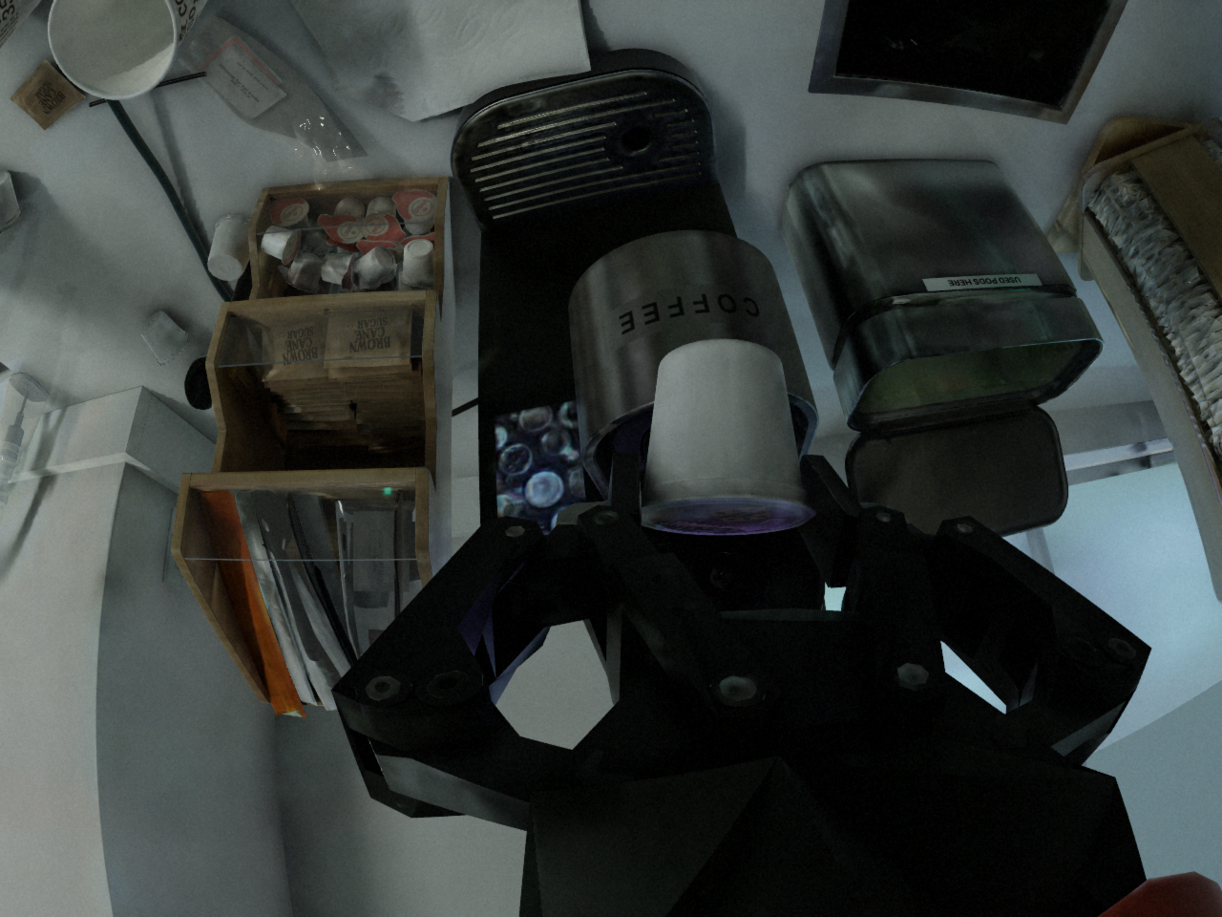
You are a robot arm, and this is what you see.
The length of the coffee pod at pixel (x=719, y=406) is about 0.055 m.
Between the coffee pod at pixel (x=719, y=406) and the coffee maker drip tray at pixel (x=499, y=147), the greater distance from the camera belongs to the coffee maker drip tray.
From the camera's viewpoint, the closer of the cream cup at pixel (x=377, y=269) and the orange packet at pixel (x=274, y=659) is the orange packet.
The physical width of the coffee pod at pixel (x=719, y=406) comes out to 0.038 m.
